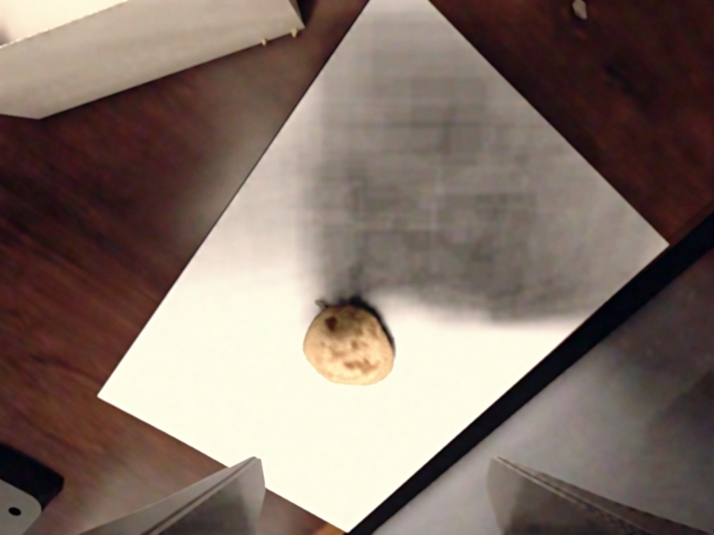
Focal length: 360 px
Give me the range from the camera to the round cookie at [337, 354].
~153 mm
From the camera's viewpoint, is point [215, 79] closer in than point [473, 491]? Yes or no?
Yes
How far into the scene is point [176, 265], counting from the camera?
~152 mm
